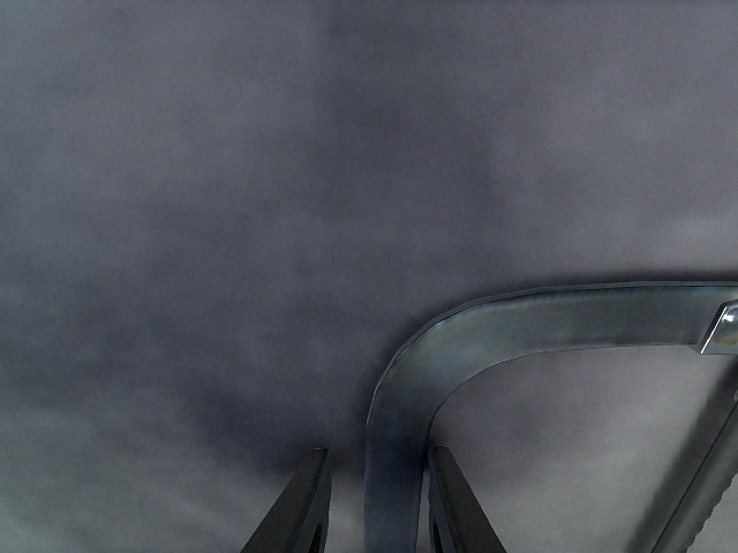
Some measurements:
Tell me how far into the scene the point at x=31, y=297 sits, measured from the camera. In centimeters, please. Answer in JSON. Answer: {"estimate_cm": 7.7}
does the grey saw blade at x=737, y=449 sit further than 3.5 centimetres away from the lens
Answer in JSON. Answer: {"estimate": true}
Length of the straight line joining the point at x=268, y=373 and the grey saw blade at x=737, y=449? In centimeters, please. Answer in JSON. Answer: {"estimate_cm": 12.3}
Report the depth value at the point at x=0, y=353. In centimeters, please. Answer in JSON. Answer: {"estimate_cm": 8.3}
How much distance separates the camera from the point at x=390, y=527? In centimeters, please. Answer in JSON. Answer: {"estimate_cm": 10.1}
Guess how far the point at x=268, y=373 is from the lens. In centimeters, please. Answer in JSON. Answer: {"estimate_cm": 8.4}
